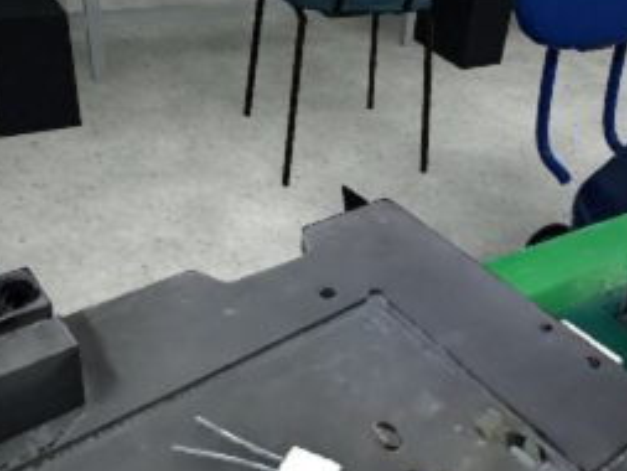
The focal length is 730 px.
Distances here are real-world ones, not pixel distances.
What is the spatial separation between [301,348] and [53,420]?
0.052m

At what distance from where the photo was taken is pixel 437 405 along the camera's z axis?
0.157 meters

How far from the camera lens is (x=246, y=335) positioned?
0.553ft

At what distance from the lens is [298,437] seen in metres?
0.149

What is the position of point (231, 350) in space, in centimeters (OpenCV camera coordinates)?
(-1.7, 2.5, 16.5)

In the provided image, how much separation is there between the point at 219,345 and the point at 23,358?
4.1 cm

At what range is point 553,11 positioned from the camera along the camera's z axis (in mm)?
983

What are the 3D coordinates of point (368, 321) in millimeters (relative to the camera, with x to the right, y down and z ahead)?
(14, 21, 178)

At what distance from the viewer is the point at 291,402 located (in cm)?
15.6

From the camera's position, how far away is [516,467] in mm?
145

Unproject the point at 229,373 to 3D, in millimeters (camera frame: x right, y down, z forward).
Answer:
(-17, 30, 162)

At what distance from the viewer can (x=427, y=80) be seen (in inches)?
75.63

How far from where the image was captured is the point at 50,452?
14.2 centimetres

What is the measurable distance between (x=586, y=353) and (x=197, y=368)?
0.299ft

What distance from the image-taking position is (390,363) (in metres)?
0.167
